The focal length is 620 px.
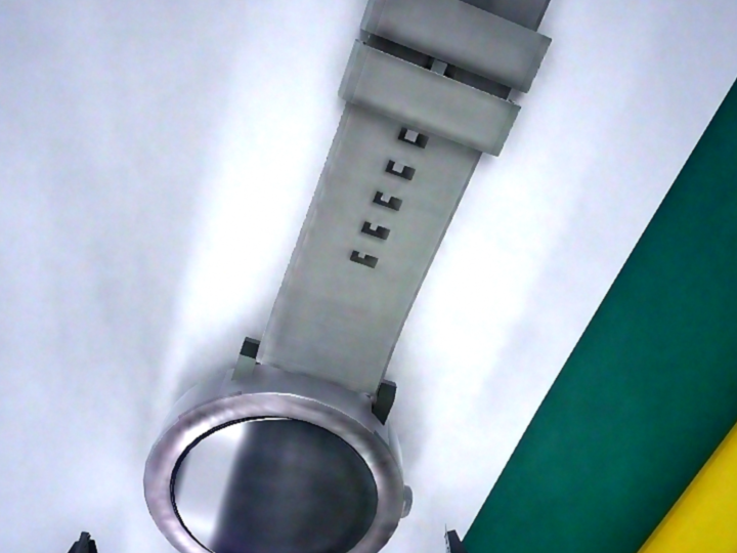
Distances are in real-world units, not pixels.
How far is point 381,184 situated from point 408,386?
41 mm

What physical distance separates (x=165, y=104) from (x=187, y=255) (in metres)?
0.03

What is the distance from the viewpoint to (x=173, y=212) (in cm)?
10.1

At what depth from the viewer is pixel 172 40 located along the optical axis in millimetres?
90

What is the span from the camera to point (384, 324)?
10.6 cm

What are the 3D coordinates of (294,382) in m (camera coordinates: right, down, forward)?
(-0.012, 0.018, 0.103)

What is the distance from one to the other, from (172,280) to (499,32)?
0.07 metres

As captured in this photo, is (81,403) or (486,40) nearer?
(486,40)

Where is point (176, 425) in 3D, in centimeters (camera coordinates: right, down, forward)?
(-3.2, 2.5, 10.3)

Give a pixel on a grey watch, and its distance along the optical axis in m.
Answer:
(337, 482), 0.108 m

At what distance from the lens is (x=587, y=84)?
0.303 feet

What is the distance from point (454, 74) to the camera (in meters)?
0.09

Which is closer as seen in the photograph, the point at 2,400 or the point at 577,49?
the point at 577,49

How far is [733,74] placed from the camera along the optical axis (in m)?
0.09

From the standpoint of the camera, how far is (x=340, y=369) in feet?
0.35

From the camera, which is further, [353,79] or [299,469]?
[299,469]

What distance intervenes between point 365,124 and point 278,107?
0.045ft

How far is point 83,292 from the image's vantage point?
108mm
